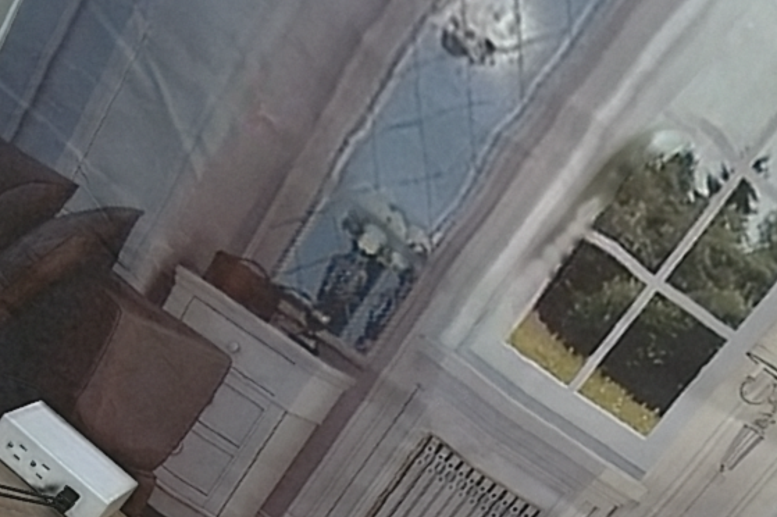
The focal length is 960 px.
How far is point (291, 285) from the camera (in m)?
0.952
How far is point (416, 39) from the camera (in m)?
0.863
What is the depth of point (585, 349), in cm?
91.0
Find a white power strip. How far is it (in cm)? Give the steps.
Position in the image: (24, 446)
Opposite edges: (4, 415), (115, 512)
Size in the image = sqrt((115 - 4)^2 + (512 - 415)^2) = 147 px
Actual size ≈ 14.9 cm
Distance = focal length * actual size / size in the image = 960 * 14.9 / 147 = 97.3 cm
